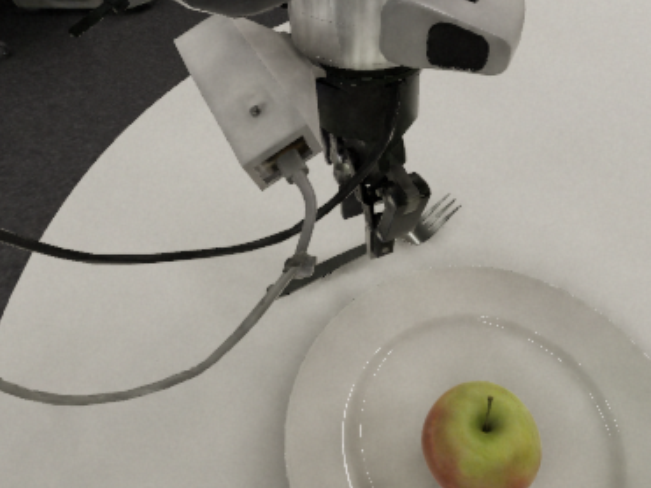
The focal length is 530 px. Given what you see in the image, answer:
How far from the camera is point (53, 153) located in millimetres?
1813

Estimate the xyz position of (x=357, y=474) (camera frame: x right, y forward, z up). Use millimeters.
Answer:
(20, 333, -145)

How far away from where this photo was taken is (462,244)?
0.470m

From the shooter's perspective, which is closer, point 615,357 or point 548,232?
point 615,357

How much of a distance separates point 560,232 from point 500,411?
0.783 ft

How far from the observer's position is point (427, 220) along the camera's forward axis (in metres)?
0.493

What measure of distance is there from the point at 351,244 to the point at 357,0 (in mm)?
259

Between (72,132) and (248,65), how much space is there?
72.28 inches

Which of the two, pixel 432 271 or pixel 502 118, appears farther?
pixel 502 118

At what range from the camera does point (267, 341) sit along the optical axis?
0.422 m

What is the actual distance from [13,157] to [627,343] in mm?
1955

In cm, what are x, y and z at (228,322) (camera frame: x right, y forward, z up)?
(-7.8, 43.7, -6.4)

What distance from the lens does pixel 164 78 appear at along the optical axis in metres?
2.082

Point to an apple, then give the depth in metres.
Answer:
(467, 450), 0.278 metres

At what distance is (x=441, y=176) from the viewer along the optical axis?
0.532 metres

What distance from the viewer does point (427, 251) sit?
0.468m

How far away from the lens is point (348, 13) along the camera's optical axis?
0.256 m

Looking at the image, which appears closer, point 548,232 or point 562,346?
point 562,346
